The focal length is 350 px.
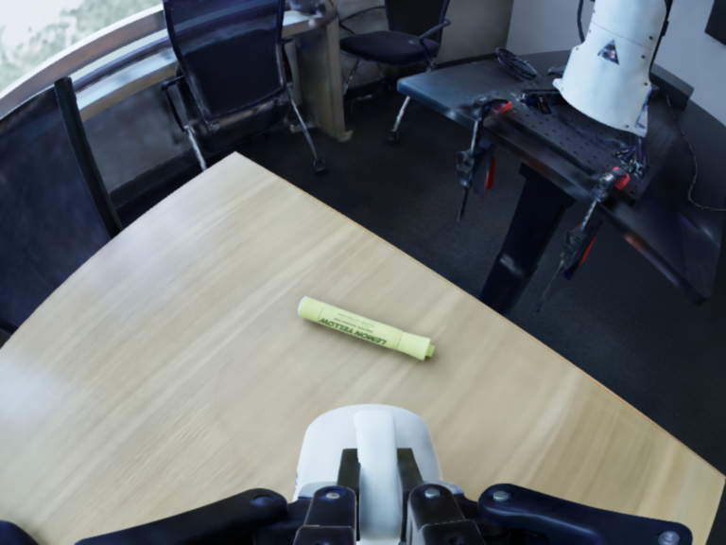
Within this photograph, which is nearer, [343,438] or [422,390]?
[343,438]

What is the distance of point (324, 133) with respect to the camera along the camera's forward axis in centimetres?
180.4

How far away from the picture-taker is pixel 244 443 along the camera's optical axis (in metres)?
0.240

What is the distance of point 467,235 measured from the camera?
1341 mm

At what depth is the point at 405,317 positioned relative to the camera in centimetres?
30.5

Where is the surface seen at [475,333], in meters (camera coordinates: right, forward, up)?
(0.099, 0.294, -0.054)

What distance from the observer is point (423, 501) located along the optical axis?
0.079m

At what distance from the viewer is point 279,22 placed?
1.012 m

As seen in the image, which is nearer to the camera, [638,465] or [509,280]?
[638,465]

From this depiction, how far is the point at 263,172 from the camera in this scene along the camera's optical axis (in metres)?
0.435

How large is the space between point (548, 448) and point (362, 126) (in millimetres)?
1890

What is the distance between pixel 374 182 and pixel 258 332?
52.50 inches

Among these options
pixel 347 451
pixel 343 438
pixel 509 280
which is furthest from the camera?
pixel 509 280

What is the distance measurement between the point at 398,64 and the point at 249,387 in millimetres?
1607

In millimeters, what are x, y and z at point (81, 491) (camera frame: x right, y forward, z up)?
(-258, 197, -200)

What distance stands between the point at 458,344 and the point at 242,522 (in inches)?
9.84

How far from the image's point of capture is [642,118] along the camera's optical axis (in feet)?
1.383
